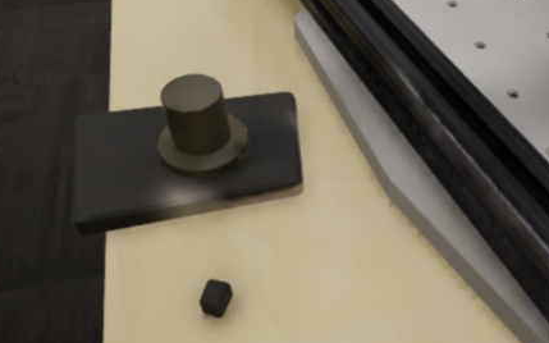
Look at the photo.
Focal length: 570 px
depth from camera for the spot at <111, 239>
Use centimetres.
23.2 centimetres
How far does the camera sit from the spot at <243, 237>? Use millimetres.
227 millimetres
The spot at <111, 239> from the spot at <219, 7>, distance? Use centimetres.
17.1 centimetres
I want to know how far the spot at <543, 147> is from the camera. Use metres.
0.232 metres
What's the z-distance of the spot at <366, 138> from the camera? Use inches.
9.6 inches
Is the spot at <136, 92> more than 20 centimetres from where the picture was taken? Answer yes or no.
yes
